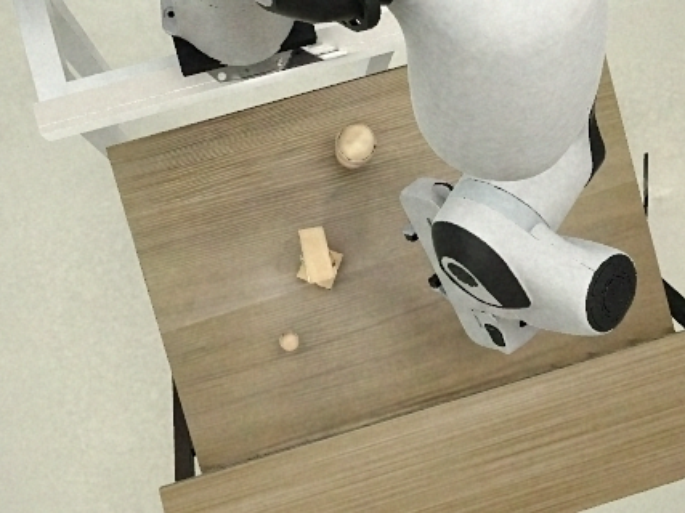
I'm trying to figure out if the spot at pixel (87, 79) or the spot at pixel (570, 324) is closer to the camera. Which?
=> Should be the spot at pixel (570, 324).
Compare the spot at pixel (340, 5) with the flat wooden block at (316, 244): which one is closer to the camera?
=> The closer one is the spot at pixel (340, 5).
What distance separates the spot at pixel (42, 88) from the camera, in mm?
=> The camera is 1041 millimeters from the spot at pixel (42, 88).
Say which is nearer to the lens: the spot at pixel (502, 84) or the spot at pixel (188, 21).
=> The spot at pixel (502, 84) is in front.
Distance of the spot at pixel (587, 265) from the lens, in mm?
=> The camera is 677 millimeters from the spot at pixel (587, 265).
